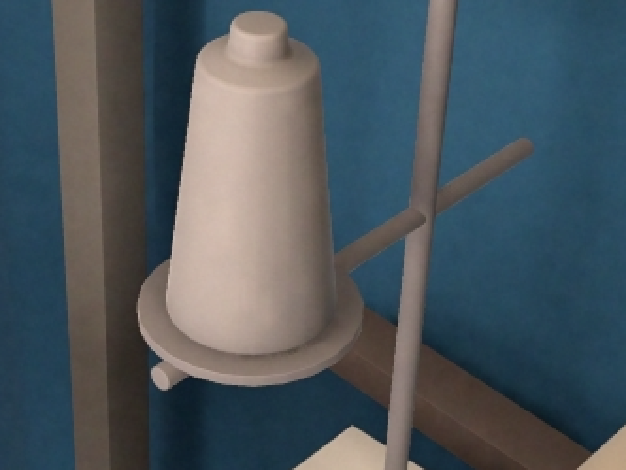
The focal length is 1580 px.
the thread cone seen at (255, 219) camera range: 577 millimeters
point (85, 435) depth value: 1236 millimeters
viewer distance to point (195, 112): 572 millimeters
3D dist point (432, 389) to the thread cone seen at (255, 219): 498 millimeters
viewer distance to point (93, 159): 1074 millimeters
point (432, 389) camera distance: 1052 millimeters
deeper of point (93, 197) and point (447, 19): Point (93, 197)
